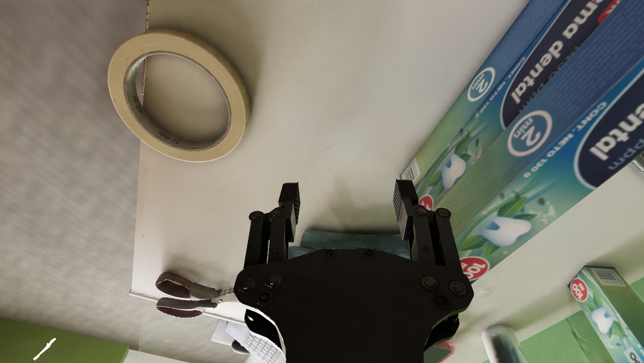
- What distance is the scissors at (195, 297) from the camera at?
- About 15.5in.
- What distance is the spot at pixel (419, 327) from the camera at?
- About 4.0in.
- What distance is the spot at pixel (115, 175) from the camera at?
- About 59.3in.
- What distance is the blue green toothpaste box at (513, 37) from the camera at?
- About 7.7in.
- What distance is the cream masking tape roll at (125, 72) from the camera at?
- About 8.8in.
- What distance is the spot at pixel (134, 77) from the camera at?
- About 9.3in.
